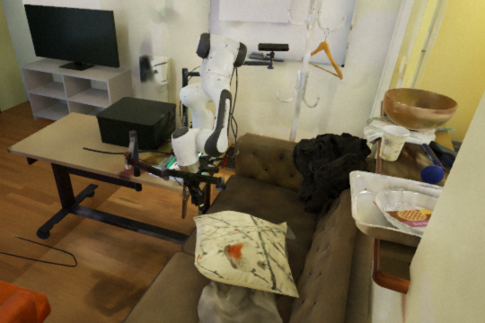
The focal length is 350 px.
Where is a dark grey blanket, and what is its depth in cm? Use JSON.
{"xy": [324, 167], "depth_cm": 185.5}
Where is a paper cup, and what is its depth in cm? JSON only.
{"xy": [390, 152], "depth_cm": 125.9}
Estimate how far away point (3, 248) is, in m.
2.35
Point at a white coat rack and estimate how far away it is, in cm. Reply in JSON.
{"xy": [304, 76], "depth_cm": 208.5}
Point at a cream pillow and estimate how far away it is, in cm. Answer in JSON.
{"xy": [240, 252], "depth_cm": 146.1}
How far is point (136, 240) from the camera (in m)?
2.42
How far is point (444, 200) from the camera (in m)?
0.72
